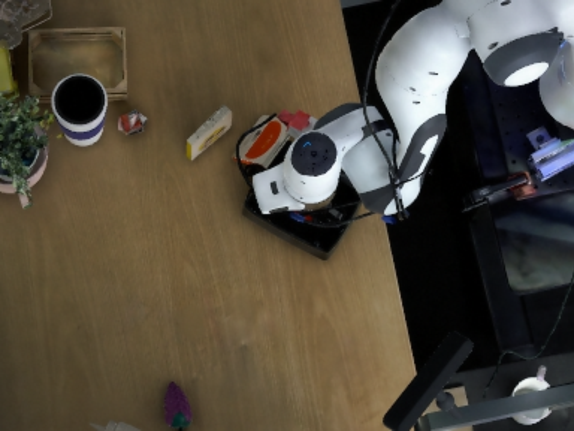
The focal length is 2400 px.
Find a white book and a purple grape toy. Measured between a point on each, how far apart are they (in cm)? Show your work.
White book: at (207, 136), depth ≈ 394.4 cm
Purple grape toy: at (177, 416), depth ≈ 386.1 cm
Gap across the image ≈ 45.4 cm
Depth gap = 394.4 − 386.1 = 8.3 cm
Straight-line distance = √(gap across the image² + depth gap²) = √(45.4² + 8.3²) = 46.2 cm
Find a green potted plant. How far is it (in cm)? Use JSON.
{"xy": [14, 162], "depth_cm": 378.9}
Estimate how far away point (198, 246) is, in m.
3.98
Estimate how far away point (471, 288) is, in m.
4.75
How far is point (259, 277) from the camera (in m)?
3.97
